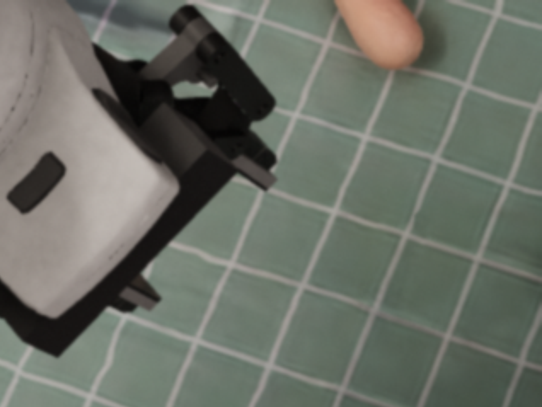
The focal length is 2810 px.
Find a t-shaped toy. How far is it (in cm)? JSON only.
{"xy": [386, 45], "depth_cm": 146.9}
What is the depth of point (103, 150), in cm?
91.5
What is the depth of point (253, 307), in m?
1.437
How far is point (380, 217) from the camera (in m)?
1.455
